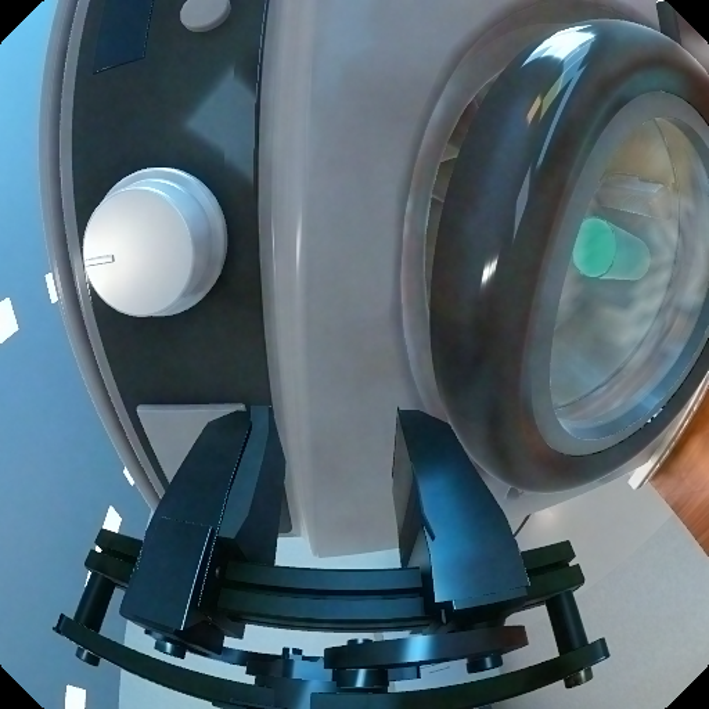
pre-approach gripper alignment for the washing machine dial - 5.2 cm to the left; 4.7 cm up
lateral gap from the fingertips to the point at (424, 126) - 2.4 cm to the right
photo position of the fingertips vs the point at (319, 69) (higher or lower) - lower
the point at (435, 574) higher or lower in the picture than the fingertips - lower
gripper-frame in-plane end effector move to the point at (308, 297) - 1.0 cm to the left; 2.9 cm up
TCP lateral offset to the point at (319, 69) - 0.5 cm to the left
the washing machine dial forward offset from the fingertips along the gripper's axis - 1.8 cm
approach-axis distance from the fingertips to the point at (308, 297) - 2.9 cm
